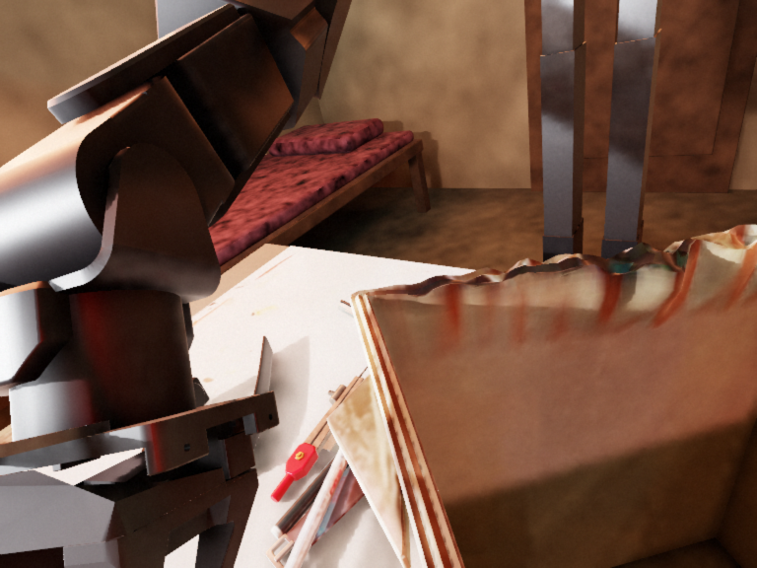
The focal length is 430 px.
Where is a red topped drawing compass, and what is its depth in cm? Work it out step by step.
Position in the image: (307, 451)
Opposite edges: (277, 502), (345, 386)
Apparent size = √((345 - 277)² + (502 - 386)²) = 134 px
True size ≈ 8.6 cm
Depth = focal length × true size / apparent size = 430 × 8.6 / 134 = 27.6 cm
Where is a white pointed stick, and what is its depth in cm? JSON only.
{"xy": [303, 548], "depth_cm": 21.1}
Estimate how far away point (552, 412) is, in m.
0.13
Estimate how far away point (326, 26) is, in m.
0.35
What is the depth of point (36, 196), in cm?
14.1
